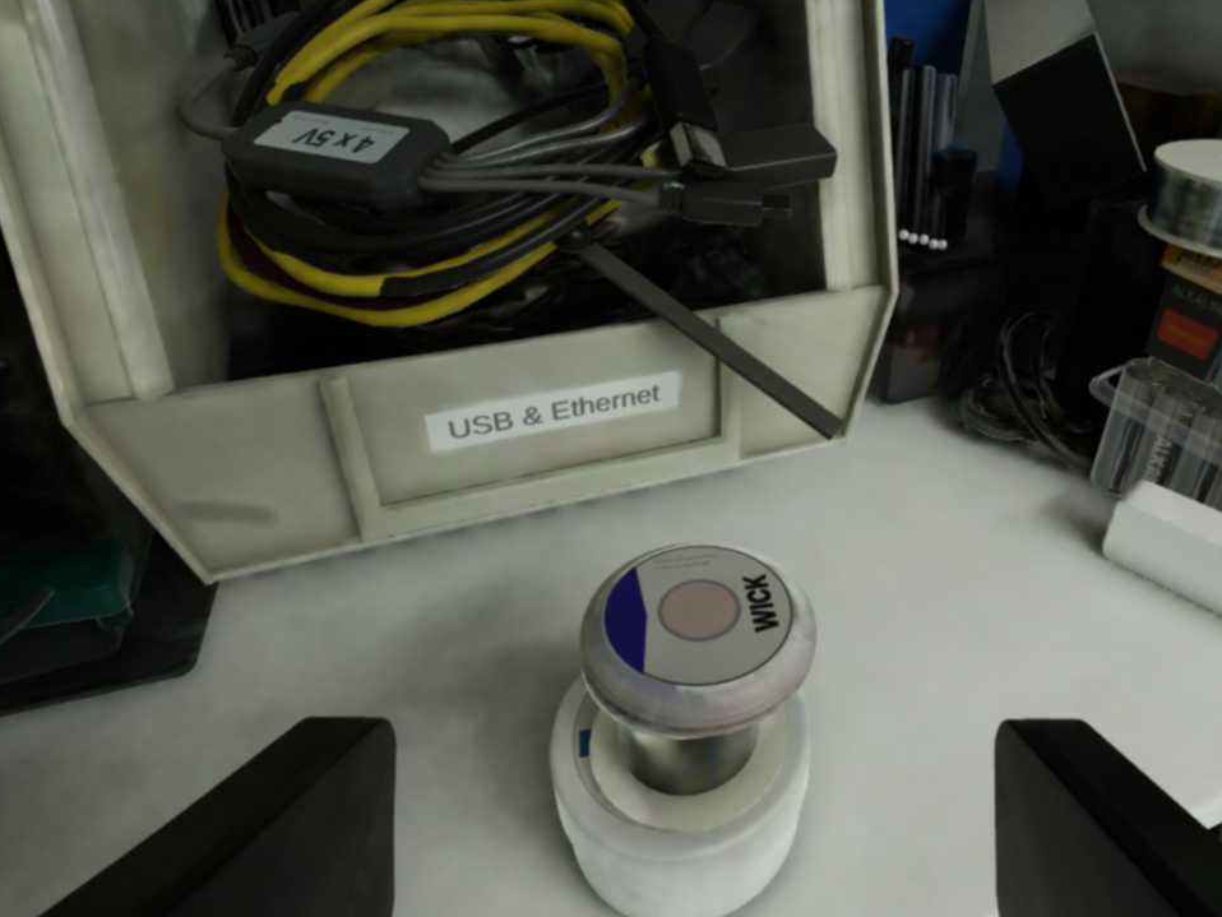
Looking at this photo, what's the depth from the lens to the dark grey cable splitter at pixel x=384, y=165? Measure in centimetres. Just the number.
19.9
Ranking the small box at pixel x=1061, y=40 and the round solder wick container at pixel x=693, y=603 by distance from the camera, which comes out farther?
small box
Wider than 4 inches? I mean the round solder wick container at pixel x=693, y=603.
No.
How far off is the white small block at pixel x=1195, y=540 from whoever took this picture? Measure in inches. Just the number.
9.7
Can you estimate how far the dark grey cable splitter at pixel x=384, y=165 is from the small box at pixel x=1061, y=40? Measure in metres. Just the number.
0.240
